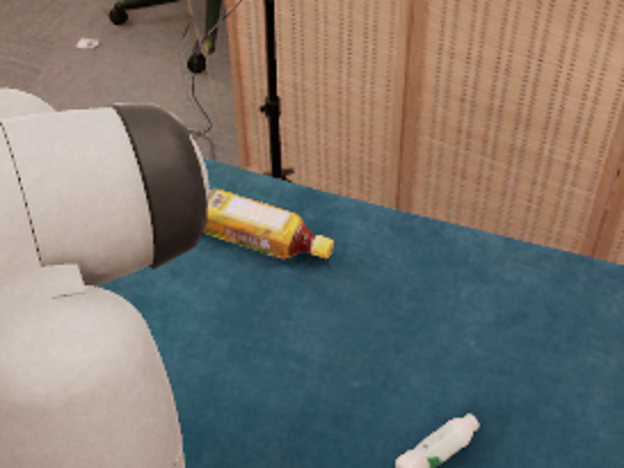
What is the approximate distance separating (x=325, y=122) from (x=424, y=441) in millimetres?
1200

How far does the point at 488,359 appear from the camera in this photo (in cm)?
123.6

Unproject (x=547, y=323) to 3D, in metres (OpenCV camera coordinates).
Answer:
(0.339, 0.128, 1.277)

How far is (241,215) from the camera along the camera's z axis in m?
1.35

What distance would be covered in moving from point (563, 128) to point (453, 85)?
26.9 cm

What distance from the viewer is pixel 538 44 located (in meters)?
1.63

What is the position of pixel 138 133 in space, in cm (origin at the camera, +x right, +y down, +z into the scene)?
(-9.9, -5.8, 52.3)

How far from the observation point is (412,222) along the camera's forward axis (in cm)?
142.0

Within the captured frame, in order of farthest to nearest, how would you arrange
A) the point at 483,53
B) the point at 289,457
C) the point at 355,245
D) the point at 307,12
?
the point at 307,12 > the point at 483,53 > the point at 355,245 > the point at 289,457

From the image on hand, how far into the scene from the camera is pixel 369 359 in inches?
48.82

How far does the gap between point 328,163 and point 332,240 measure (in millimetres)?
956

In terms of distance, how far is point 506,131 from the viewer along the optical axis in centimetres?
181.8

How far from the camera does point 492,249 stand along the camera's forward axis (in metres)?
1.38

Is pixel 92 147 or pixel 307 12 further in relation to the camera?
pixel 307 12

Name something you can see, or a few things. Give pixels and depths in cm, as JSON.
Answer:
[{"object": "white small bottle", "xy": [444, 439], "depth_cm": 111.1}, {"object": "yellow bottle", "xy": [241, 218], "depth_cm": 135.0}]

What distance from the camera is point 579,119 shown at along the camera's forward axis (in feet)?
5.45

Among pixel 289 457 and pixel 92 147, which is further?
pixel 289 457

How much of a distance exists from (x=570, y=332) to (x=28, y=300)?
93.6cm
